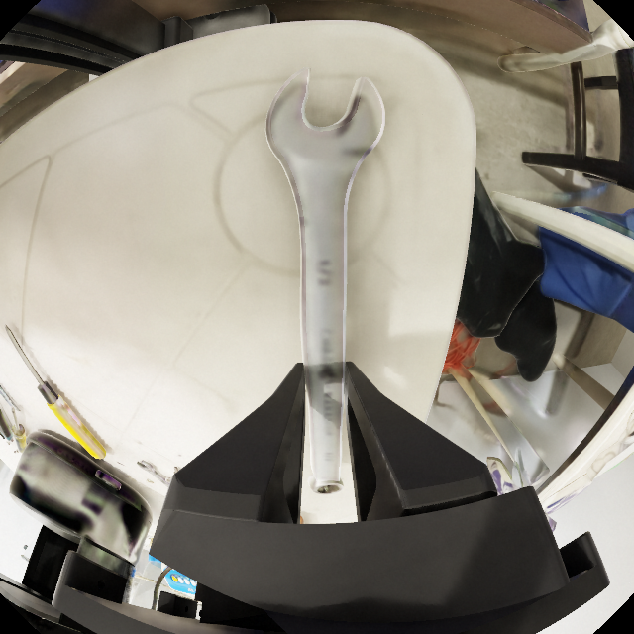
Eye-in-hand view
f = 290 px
Estimate the distance from the camera to the yellow screwdriver @ (44, 389). [millimeters] Tell me briefly. Looks like 161mm.
Give me the range from the camera to the long silver wrench @ (319, 175). [millimeters] Tell me briefly. Somewhere near 74mm.
How much distance separates the camera from point (477, 320) in millimeters? Tell me briefly. 850mm from the camera.
What's the camera-distance offset of point (330, 303) beyond point (366, 108) in millimeters? Tell me briefly. About 31mm further away.
Is point (334, 235) more in the foreground than point (332, 397)? Answer yes or no. Yes
Please tell me the depth of point (81, 520) as seen from the camera. [millimeters] Tell me briefly. Somewhere near 174mm.
